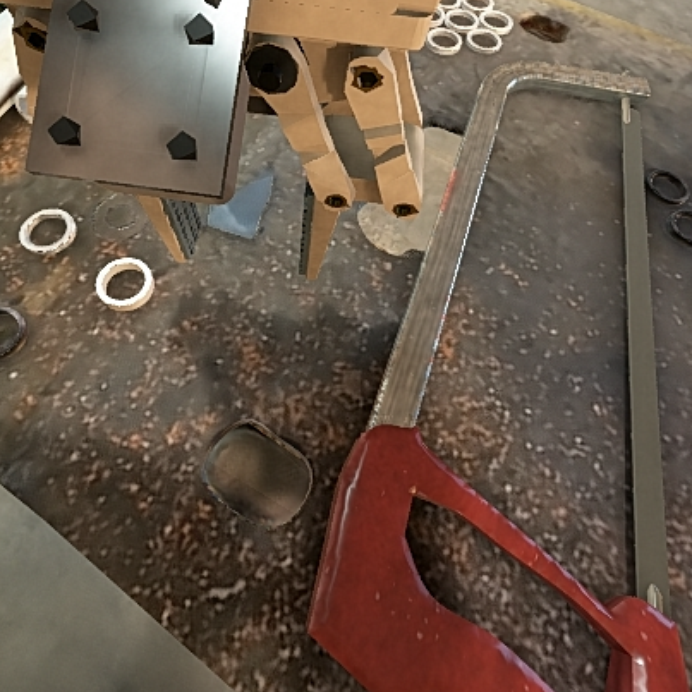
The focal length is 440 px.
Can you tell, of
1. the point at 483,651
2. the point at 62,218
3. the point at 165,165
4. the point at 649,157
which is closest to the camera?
the point at 165,165

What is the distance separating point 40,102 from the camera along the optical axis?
51 millimetres

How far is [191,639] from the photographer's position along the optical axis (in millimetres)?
176

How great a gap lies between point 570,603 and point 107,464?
0.617 ft

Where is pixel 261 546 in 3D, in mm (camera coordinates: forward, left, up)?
(189, 36, -76)

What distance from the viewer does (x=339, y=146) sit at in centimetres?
11.5

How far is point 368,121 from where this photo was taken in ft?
0.287

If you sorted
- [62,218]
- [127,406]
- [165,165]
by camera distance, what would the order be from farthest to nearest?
[62,218] > [127,406] > [165,165]

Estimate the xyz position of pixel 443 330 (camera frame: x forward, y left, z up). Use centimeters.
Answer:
(23.3, -4.7, 1.1)

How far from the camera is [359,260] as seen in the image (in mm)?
239

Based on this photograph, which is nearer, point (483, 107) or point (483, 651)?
point (483, 651)

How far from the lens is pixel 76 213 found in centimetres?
22.0

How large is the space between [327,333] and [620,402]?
143 millimetres

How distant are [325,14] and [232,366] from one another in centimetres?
16.7

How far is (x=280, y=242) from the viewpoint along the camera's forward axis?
0.234 meters

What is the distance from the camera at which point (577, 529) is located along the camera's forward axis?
213 mm

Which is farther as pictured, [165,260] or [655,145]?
[655,145]

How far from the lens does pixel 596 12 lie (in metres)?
0.354

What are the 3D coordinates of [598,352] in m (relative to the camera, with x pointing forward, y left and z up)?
(0.243, -0.124, 0.001)

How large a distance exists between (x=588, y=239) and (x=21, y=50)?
0.924 feet

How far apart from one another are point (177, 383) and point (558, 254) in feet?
0.713

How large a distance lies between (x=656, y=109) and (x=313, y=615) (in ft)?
1.251

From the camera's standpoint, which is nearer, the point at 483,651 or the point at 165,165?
the point at 165,165
